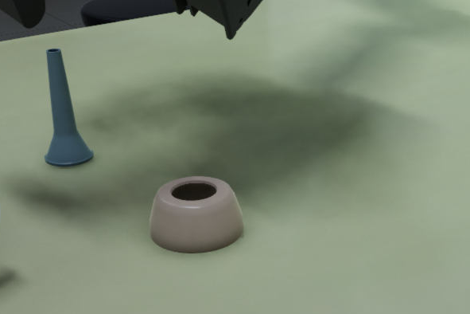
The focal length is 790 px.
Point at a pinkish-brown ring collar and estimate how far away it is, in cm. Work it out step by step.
Position in the image: (200, 206)
Edges: (150, 214), (242, 214)
Span in the image = 242 − 150 = 92 px
Physical span ≈ 3.6 cm
Depth = focal length × physical span ÷ span in the image = 790 × 3.6 ÷ 92 = 30.9 cm
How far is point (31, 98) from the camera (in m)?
0.459
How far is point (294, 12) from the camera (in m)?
0.650
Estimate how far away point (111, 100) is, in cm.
45.7
